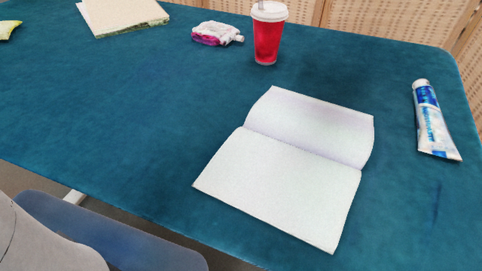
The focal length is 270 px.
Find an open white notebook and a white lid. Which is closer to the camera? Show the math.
Open white notebook: pixel (304, 156), depth ≈ 40.8 cm
White lid: pixel (280, 14), depth ≈ 54.3 cm
Compare the depths: 40.8 < 54.3
Closer to the camera: open white notebook
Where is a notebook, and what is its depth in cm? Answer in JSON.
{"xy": [83, 11], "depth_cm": 83.3}
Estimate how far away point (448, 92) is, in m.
0.56
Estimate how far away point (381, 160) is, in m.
0.42
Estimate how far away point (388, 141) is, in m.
0.46
